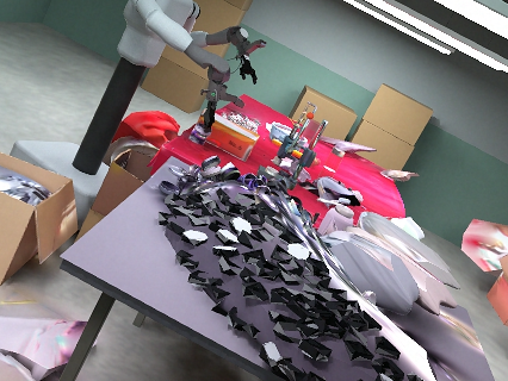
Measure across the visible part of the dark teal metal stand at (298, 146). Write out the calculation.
True span ≈ 16.2 cm
Edges: (285, 138), (315, 156)
Span in the image = √((315 - 285)² + (156 - 138)²) = 35 px
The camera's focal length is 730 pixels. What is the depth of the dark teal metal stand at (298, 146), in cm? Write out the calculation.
Distance = focal length × true span / span in the image = 730 × 16.2 / 35 = 337.9 cm
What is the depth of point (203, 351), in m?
3.074
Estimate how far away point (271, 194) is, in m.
2.561
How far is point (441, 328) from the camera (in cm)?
258.9
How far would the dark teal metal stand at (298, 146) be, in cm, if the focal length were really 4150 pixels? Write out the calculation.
Distance = focal length × true span / span in the image = 4150 × 16.2 / 35 = 1920.9 cm
